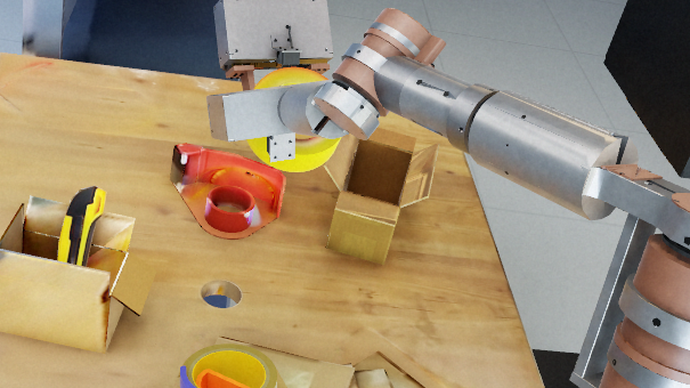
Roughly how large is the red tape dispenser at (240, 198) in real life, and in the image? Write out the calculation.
Real size ≈ 15.9 cm
Endpoints: (172, 183), (280, 207)
Size in the image = sqrt((280 - 172)^2 + (207 - 183)^2) = 111 px
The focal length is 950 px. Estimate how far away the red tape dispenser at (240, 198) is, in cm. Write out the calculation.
Distance from the camera = focal length * real size / size in the image = 950 * 15.9 / 111 = 136.1 cm
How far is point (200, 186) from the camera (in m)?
1.363
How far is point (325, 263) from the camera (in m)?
1.274
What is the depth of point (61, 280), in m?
1.020
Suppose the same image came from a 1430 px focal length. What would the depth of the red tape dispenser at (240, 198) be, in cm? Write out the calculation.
Distance from the camera = focal length * real size / size in the image = 1430 * 15.9 / 111 = 204.8 cm
